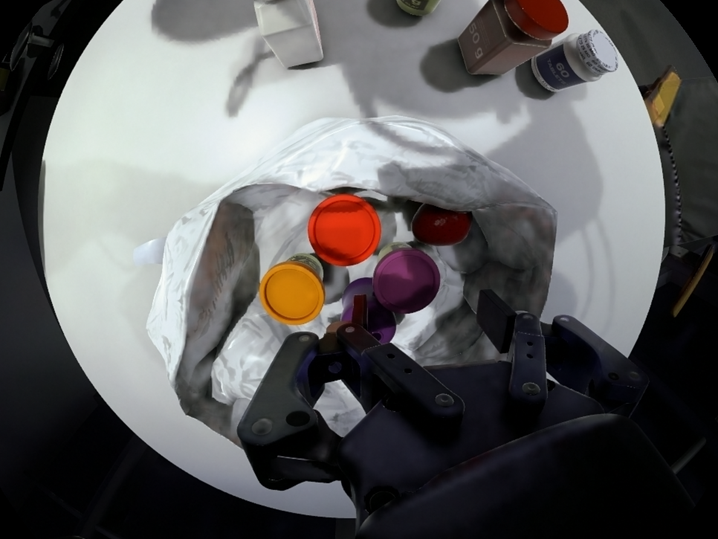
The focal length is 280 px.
> distance from camera to the surface at [403, 297]? Round it.
about 21 cm
> From this vantage point, how far off is the brown bottle @ [497, 44]? Round it.
about 14 cm
> The white bottle @ [296, 33] or the surface at [335, 8]: which one is nearer the camera?
the white bottle @ [296, 33]
